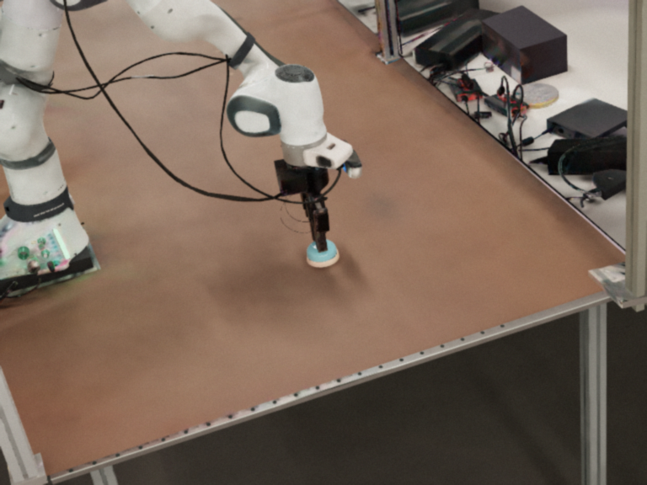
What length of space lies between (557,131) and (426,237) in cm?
47.1

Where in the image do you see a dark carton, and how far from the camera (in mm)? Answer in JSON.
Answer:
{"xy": [517, 37], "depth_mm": 2859}

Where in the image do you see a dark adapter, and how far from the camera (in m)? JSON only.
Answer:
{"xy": [608, 186], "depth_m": 2.376}

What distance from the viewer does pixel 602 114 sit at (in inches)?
102.80

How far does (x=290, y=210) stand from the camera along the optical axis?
2.515m

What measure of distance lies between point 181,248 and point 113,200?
296 millimetres

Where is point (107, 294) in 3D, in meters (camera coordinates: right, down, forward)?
(-0.432, 0.103, 2.335)

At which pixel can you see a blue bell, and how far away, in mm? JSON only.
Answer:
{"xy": [323, 262], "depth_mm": 2308}

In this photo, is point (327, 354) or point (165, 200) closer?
point (327, 354)

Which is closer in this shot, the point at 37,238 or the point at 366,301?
the point at 366,301

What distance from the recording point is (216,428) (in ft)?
6.457

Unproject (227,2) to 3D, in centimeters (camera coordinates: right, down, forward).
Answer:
(-29.7, -73.8, 359.9)

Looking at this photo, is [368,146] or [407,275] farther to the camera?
[368,146]

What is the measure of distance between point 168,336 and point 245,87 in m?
0.486

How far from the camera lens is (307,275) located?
229.8cm

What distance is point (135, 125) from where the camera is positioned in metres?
2.960

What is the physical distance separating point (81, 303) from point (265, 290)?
0.372m

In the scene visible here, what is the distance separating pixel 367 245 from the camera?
2.360 m

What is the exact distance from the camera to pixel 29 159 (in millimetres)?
2257

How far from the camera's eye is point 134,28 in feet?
11.558
